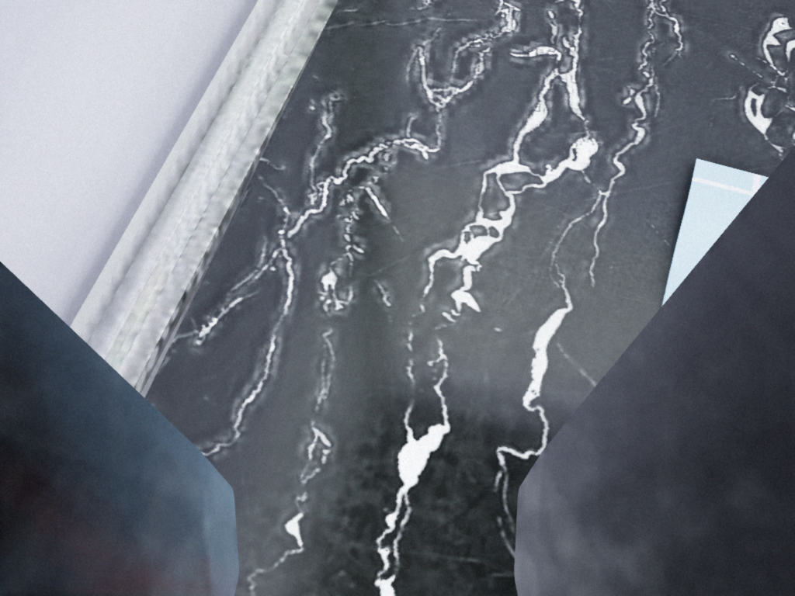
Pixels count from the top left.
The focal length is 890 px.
1. Estimate how far from the lens point (357, 473) is. Measure in cm.
33.4
2. Which way to point (270, 401) from the tool tip, left or right?
left
3. left shift needed to align gripper with point (357, 473)? (Y/N)
Y
